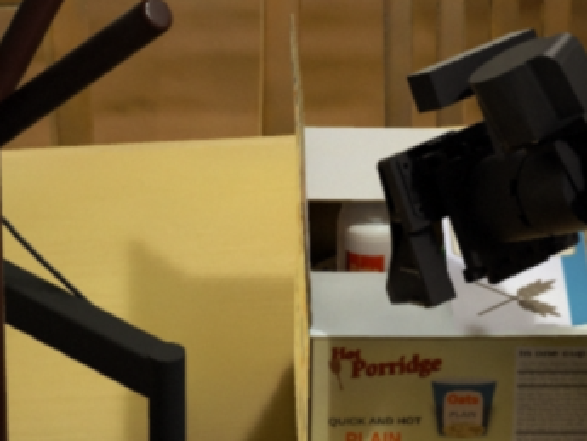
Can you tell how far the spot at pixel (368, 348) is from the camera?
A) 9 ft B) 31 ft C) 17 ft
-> A
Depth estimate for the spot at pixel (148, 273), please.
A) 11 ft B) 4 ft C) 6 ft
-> A
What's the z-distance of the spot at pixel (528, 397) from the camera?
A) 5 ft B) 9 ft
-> B
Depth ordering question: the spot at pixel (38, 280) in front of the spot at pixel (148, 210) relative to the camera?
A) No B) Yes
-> B
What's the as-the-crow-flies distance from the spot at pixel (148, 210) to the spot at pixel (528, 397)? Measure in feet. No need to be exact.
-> 2 ft
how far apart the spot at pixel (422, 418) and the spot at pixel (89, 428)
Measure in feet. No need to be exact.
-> 1 ft
